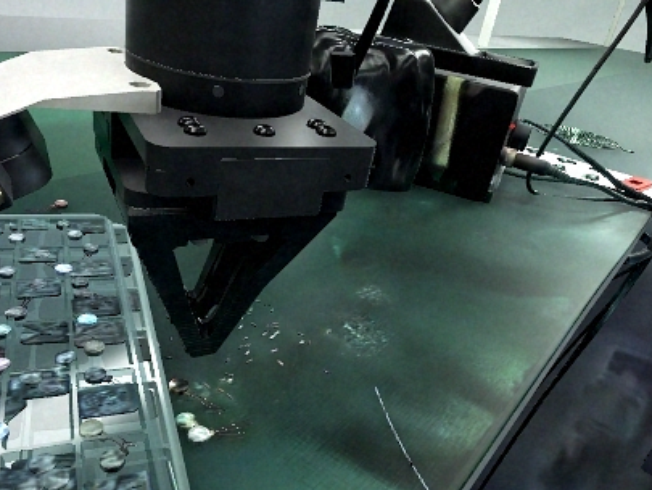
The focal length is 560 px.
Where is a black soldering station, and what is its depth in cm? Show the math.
Position in the image: (470, 163)
Edge pixels: (485, 202), (509, 83)
Apparent size = sqrt((509 - 485)^2 + (202 - 83)^2) = 121 px
True size ≈ 9.9 cm
Distance from the camera = focal length * true size / apparent size = 560 * 9.9 / 121 = 45.8 cm
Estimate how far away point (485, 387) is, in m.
0.258
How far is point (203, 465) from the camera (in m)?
0.195
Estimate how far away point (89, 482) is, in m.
0.171
